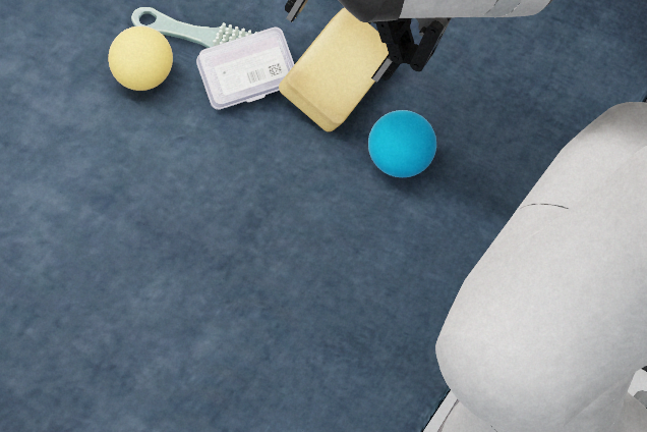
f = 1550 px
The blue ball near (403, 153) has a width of 6cm.
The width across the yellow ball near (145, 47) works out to 6cm.
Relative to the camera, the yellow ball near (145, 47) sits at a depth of 153cm.
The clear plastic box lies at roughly 153cm from the camera.
